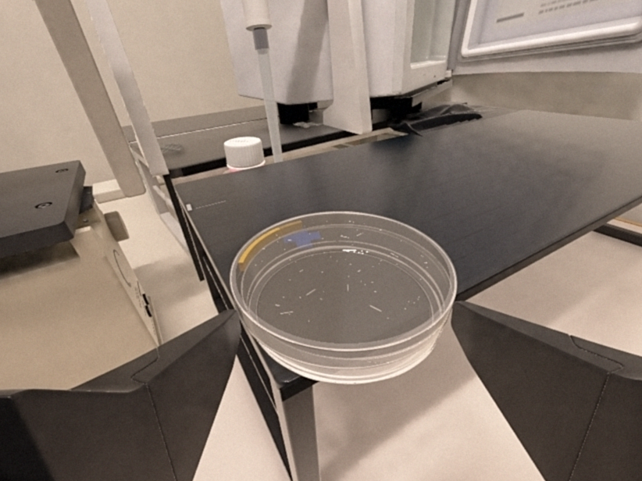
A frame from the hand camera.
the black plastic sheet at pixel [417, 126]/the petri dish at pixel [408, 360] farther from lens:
the black plastic sheet
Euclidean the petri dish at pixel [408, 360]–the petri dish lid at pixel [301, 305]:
0.04m
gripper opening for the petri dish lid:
0.08m
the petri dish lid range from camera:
0.10m
